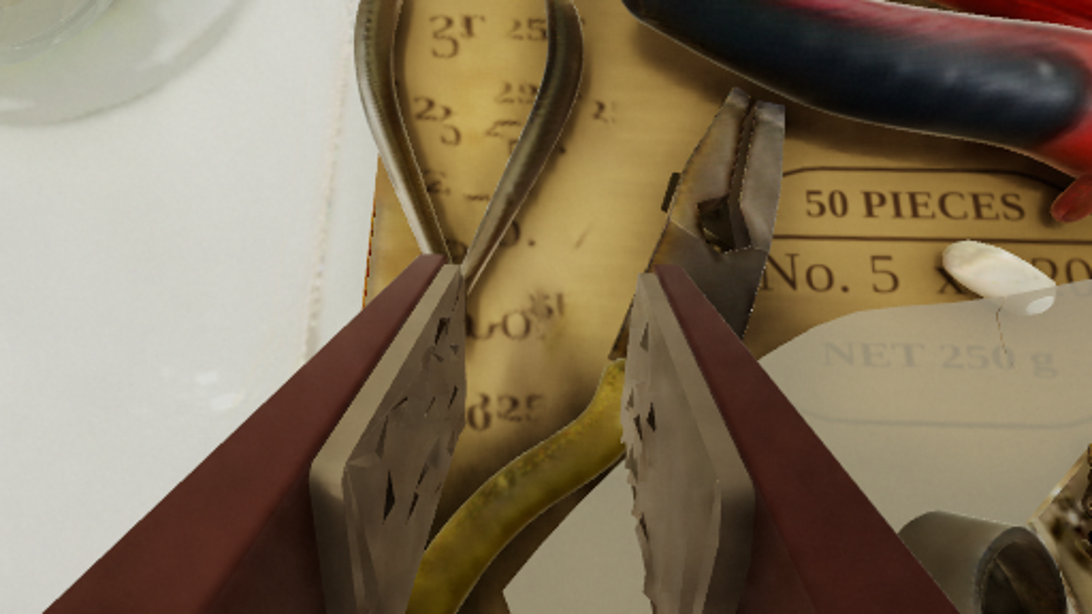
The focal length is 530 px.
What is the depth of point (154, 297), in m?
0.147
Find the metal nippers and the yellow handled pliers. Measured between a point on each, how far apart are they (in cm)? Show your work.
Metal nippers: at (561, 35), depth ≈ 11.1 cm
Yellow handled pliers: at (747, 231), depth ≈ 9.7 cm
Gap in the image plane ≈ 5.5 cm
Depth gap = 11.1 - 9.7 = 1.4 cm
Total distance = √(gap in the image plane² + depth gap²) = √(5.5² + 1.4²) = 5.7 cm
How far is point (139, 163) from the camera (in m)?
0.157
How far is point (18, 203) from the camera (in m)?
0.154
